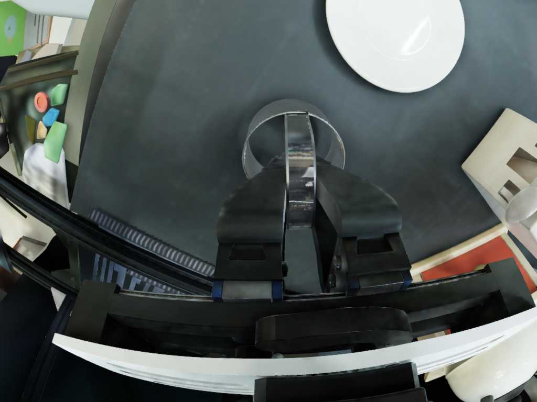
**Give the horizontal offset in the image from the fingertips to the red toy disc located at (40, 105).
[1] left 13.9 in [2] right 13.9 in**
[1] left 13.9 in

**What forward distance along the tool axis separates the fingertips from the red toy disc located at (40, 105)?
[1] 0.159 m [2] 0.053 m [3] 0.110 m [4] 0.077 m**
[1] 0.159 m

